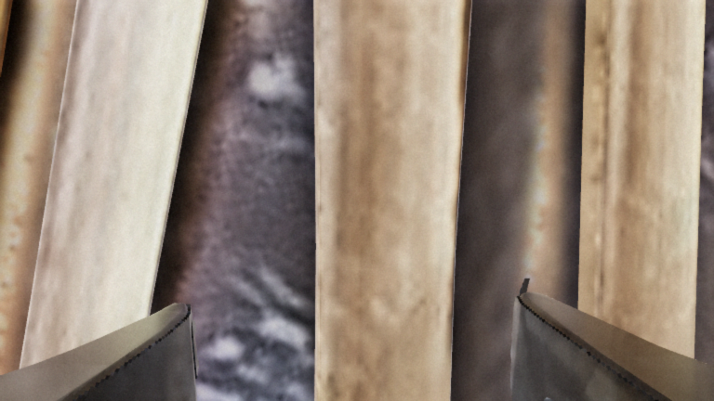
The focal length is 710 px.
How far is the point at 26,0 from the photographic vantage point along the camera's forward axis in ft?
0.48

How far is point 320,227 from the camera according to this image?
13.4 cm

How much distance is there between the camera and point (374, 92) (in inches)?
5.19

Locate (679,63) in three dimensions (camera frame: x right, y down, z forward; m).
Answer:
(0.061, -0.026, 0.134)

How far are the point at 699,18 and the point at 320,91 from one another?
7.3 cm

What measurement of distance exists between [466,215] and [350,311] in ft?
0.11

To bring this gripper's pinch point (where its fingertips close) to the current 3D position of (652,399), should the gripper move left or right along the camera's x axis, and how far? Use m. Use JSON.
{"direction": "right", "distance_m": 0.026}

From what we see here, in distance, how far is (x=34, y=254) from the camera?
14.8 cm

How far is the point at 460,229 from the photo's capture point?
149mm

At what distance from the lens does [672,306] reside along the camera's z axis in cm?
13.8

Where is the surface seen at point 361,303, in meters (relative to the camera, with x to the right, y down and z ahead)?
(0.001, 0.020, 0.135)

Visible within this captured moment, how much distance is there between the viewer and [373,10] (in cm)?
13.0

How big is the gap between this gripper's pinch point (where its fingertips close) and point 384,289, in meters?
0.03

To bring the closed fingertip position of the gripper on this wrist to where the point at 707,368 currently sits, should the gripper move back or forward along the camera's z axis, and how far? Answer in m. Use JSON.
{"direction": "back", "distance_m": 0.043}

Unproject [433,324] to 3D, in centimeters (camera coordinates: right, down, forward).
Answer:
(1.5, 2.4, 13.8)

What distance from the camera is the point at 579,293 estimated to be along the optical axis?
5.57 inches

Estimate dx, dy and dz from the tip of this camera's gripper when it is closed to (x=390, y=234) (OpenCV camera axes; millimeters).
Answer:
(7, -14, 23)

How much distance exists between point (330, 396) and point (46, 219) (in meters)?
0.06

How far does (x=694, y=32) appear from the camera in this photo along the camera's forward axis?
13.5 centimetres

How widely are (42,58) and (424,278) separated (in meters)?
0.09

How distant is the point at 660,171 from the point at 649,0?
32 millimetres

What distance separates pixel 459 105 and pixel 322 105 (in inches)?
1.04
